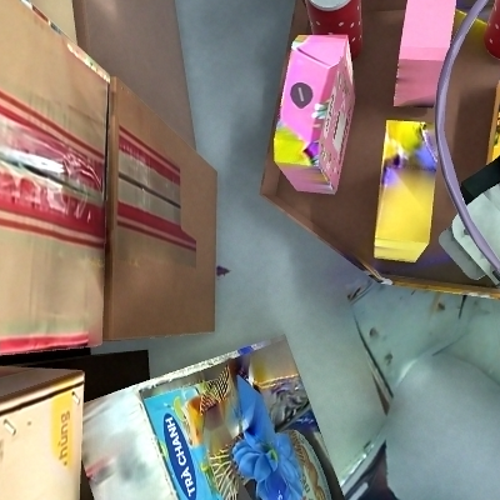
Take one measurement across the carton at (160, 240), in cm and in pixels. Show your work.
True size ≈ 22.1 cm
Endpoints: (158, 337), (164, 121)
Size in pixels = √((164 − 158)² + (337 − 121)²) = 216 px
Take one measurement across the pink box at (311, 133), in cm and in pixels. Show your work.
True size ≈ 17.8 cm
Endpoints: (301, 191), (330, 35)
Size in pixels = √((330 − 301)² + (191 − 35)²) = 159 px
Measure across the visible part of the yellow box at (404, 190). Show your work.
True size ≈ 4.6 cm
Endpoints: (380, 188), (433, 193)
Size in pixels = √((433 − 380)² + (193 − 188)²) = 53 px
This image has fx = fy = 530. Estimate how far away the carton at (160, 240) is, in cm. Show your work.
Depth = focal length × true size / size in pixels = 530 × 22.1 / 216 = 54.2 cm
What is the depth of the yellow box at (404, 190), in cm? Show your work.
Depth = focal length × true size / size in pixels = 530 × 4.6 / 53 = 46.0 cm
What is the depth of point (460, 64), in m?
0.640
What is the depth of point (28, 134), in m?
0.345
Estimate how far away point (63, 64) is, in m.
0.383
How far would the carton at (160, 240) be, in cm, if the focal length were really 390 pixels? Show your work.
Depth = focal length × true size / size in pixels = 390 × 22.1 / 216 = 39.9 cm
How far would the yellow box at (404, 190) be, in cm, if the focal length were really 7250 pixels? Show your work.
Depth = focal length × true size / size in pixels = 7250 × 4.6 / 53 = 629.2 cm
